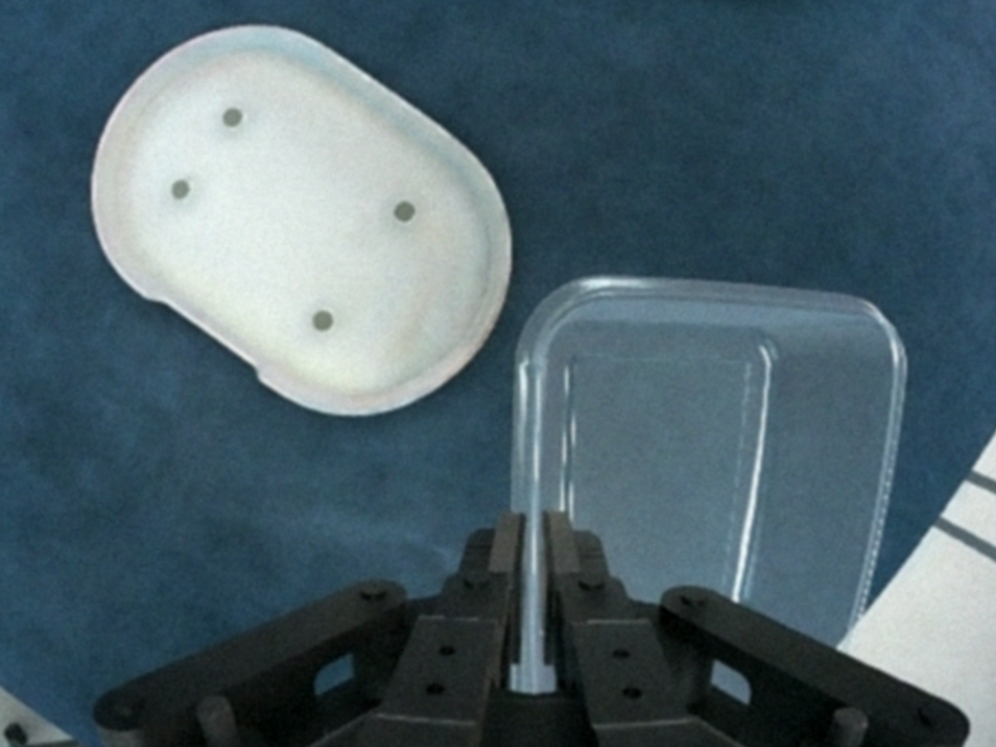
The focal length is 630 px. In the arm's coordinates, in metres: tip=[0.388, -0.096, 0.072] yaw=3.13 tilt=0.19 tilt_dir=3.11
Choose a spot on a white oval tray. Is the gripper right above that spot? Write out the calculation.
White oval tray: at (392, 293)
Where the gripper would land: (487, 449)
Offset right in the image ≈ -0.036 m
Offset up in the image ≈ 0.062 m
Image right, in the arm's axes = (cos(yaw), sin(yaw)) = (cos(3.13), sin(3.13)) = (-1.000, 0.012)
Image up, in the arm's axes = (-sin(yaw), cos(yaw)) = (-0.012, -1.000)
Move = offset right × image right + offset up × image up = -0.036 × (-1.000, 0.012) + 0.062 × (-0.012, -1.000) = (0.035, -0.062) m
Goal = tip + move = (0.388, -0.096) + (0.035, -0.062) = (0.423, -0.158) m
Distance to move = √(0.035² + (-0.062)²) = 0.071 m
Lined up (within 0.02 m)? 0.071 ≥ 0.02, so no
